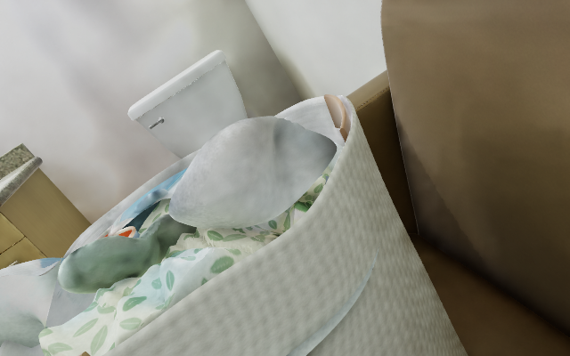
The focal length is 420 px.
(1) Report the depth value at point 426,246. [cm] Tell me briefly.
Solution: About 73.4 cm.
(2) Estimate how far point 321,348 lies from point 526,198 in the physical scene. [cm] Tell me briefly.
Solution: Somewhere around 30.5 cm.
(3) Looking at this photo, is point 427,122 or point 223,205 farther from where the picture was taken? Tell me briefly.
Solution: The more distant is point 427,122.
(4) Of point 526,198 and point 157,330, which is a longer way from the camera? Tell me briefly.
Solution: Point 526,198 is more distant.
